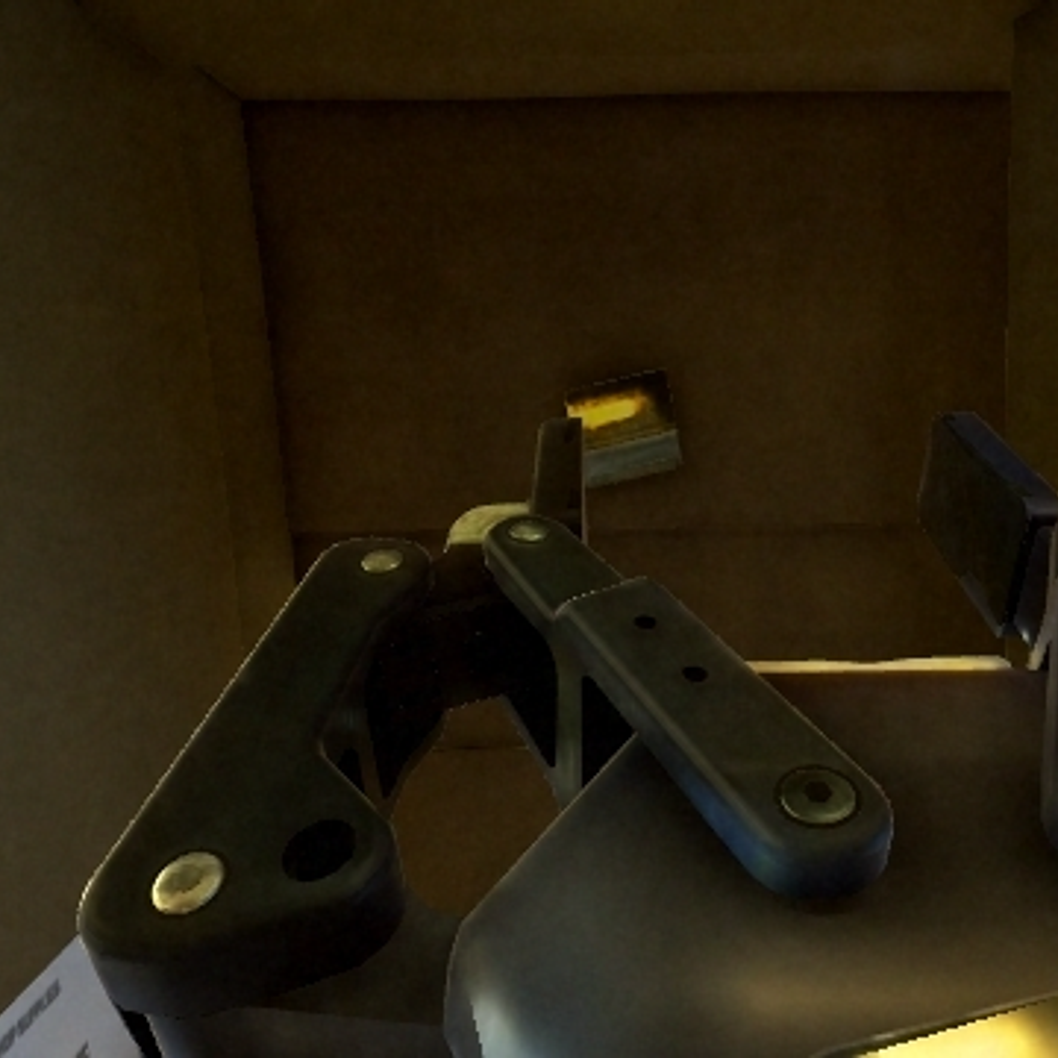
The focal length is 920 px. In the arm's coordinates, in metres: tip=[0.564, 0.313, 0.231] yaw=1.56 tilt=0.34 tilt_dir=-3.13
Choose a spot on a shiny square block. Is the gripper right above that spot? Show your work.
Shiny square block: pixel (627, 439)
Where the gripper would land: (656, 407)
Gap right in the picture: about -0.012 m
Gap up in the picture: about -0.013 m
Picture right, in the arm's axes = (cos(yaw), sin(yaw)) = (cos(1.56), sin(1.56)) = (0.011, 1.000)
Picture up, in the arm's axes = (-sin(yaw), cos(yaw)) = (-1.000, 0.011)
Move = gap right * picture right + gap up * picture up = -0.012 * (0.011, 1.000) + (-0.013) * (-1.000, 0.011) = (0.013, -0.012) m
Goal = tip + move = (0.564, 0.313) + (0.013, -0.012) = (0.577, 0.301) m
Distance to move = sqrt(0.013^2 + (-0.012)^2) = 0.018 m
Lined up (within 0.02 m)? 0.018 < 0.02, so yes
